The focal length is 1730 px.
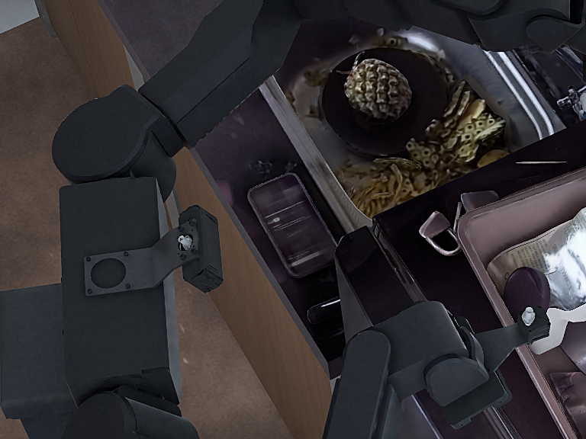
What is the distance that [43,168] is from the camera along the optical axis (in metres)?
3.732

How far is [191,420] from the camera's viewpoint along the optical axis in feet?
10.999

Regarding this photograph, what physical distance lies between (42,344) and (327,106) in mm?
899

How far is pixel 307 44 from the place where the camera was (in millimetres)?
2803

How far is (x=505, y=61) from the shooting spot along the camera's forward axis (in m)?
2.642

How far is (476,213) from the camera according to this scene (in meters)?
2.022

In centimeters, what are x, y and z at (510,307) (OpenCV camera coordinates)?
(25.1, 10.2, 200.1)

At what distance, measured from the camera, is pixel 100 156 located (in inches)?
79.40

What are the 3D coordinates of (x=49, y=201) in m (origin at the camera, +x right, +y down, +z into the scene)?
(-0.518, -0.038, 3.680)

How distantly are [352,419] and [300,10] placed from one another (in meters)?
0.699

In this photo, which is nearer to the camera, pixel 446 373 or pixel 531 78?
pixel 446 373

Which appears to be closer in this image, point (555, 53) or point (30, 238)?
point (555, 53)

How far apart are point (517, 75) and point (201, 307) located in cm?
109.3

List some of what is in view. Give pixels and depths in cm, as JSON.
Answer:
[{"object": "peeled pineapple", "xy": [391, 89], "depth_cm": 271.0}, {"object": "padlock", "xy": [432, 223], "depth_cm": 212.2}]

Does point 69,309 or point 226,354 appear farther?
point 226,354

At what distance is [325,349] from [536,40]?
0.627 meters

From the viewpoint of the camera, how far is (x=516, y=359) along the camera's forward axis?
202.1 cm

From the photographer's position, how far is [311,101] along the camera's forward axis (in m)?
2.821
